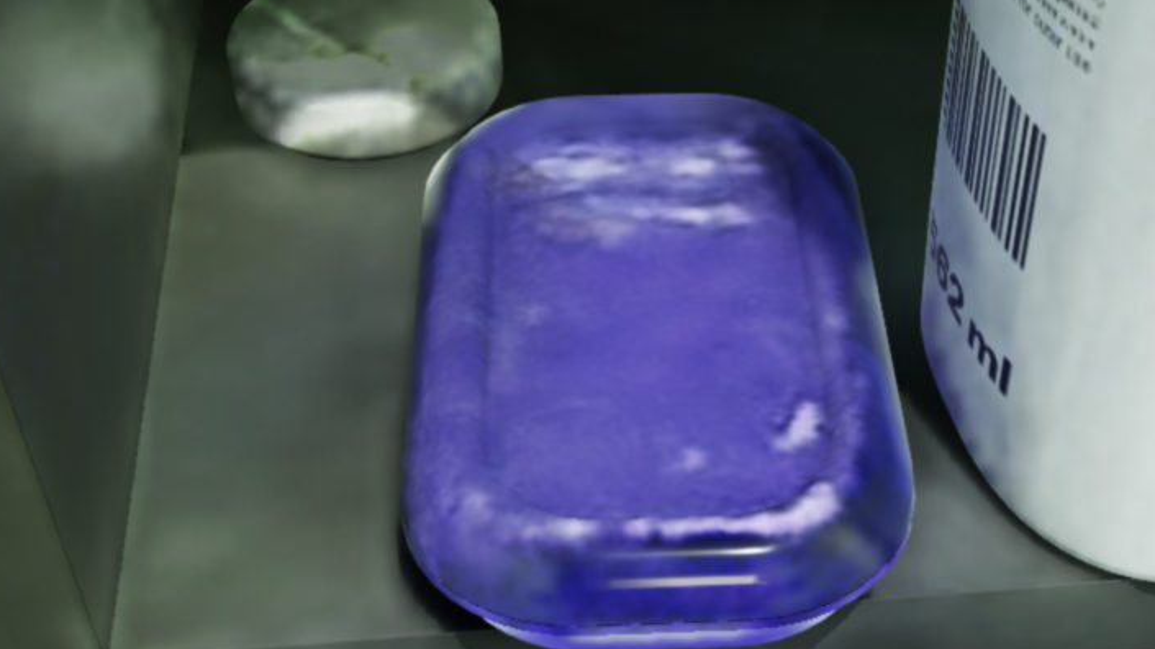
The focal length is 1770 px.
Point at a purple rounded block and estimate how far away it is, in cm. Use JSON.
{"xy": [566, 481], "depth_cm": 23.0}
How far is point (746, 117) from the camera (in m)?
0.284
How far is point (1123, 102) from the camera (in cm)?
19.7
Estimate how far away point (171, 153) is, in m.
0.304
